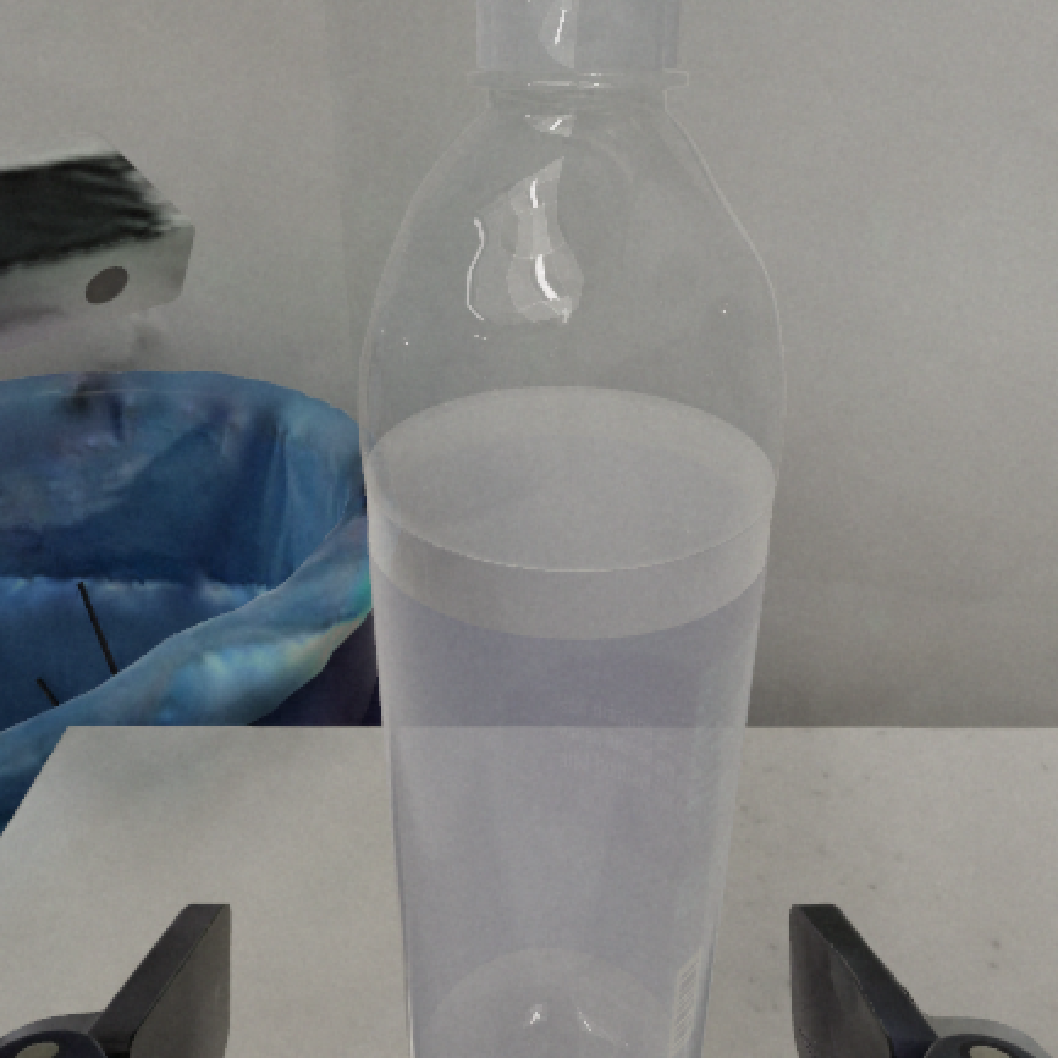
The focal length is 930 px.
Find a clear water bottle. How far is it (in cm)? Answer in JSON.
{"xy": [521, 355], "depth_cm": 12.4}
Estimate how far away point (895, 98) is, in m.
0.504
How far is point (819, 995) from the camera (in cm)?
12.5
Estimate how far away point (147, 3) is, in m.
0.824
